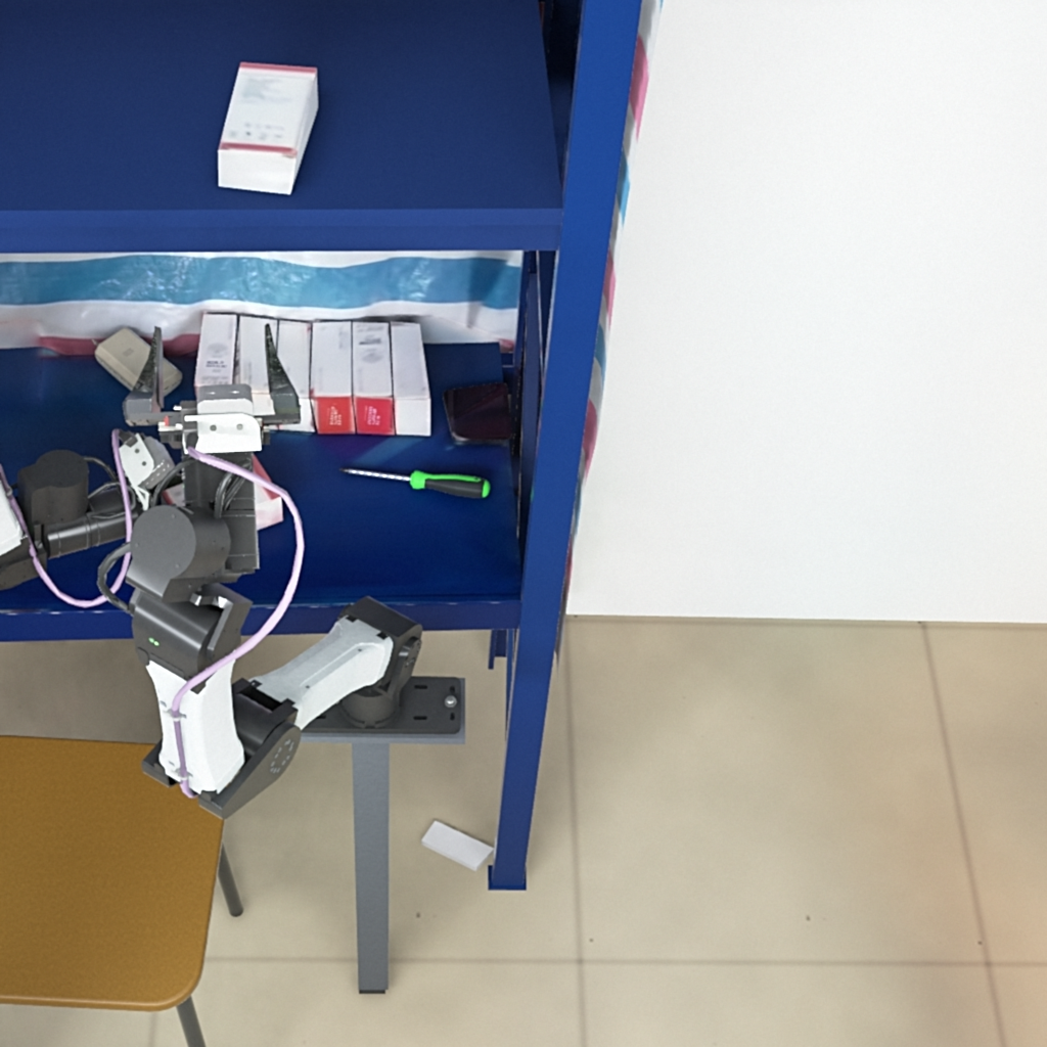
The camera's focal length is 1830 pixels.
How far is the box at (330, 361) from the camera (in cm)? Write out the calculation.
Actual span ≈ 14.4 cm
Edges: (329, 322), (333, 433)
Apparent span = √((333 - 329)² + (433 - 322)²) = 111 px
Distance from the camera = focal length × actual span / apparent span = 1830 × 14.4 / 111 = 237.4 cm
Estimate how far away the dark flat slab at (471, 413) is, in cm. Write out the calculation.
Actual span ≈ 8.1 cm
Edges: (446, 416), (510, 410)
Apparent span = √((510 - 446)² + (416 - 410)²) = 64 px
Distance from the camera = focal length × actual span / apparent span = 1830 × 8.1 / 64 = 231.6 cm
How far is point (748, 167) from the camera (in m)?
2.267
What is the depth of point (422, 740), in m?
2.009
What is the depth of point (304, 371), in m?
2.263
